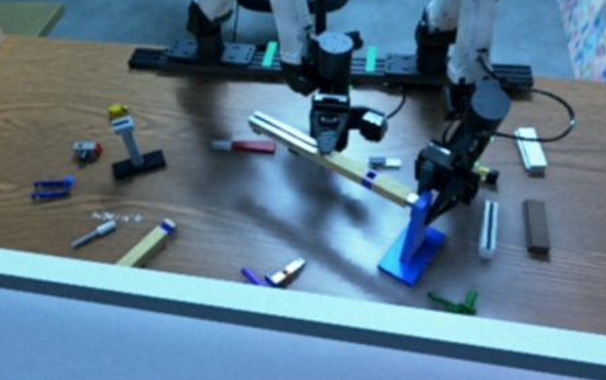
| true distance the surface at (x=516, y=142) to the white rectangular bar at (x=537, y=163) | 8 cm. |
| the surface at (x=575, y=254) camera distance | 87 cm. |
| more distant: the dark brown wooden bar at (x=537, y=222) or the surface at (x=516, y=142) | The surface at (x=516, y=142). |
